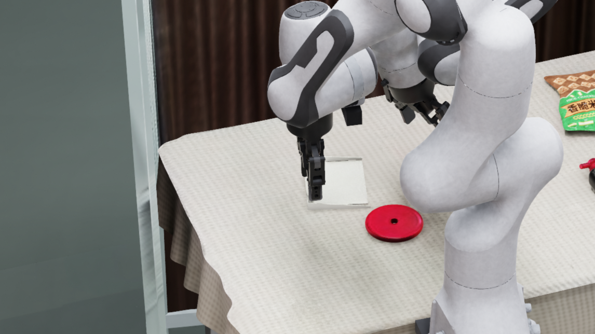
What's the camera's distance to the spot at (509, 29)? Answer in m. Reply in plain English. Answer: Seen from the camera, the spot at (509, 29) lies at a depth of 3.71 m.
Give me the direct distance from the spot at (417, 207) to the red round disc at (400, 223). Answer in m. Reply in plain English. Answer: The distance from the spot at (417, 207) to the red round disc at (400, 223) is 0.49 m.
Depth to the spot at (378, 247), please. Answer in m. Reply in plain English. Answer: The camera depth at the spot at (378, 247) is 4.36 m.
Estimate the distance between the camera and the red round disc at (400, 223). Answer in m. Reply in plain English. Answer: The red round disc at (400, 223) has a depth from the camera of 4.39 m.
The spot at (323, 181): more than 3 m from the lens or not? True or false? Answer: True.
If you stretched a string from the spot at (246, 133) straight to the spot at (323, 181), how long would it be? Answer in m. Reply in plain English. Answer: The estimated distance from the spot at (323, 181) to the spot at (246, 133) is 0.43 m.
